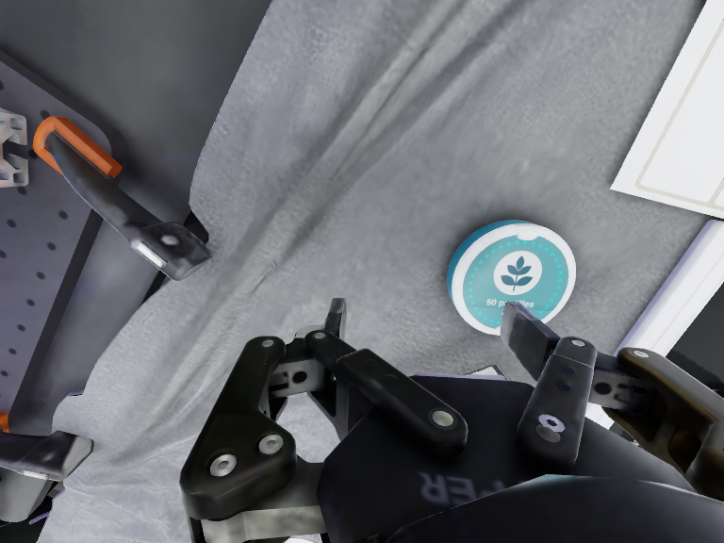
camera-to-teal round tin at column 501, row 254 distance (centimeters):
18
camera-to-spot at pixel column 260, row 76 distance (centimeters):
16
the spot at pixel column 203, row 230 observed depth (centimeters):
22
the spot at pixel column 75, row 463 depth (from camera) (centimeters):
24
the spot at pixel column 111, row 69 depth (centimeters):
17
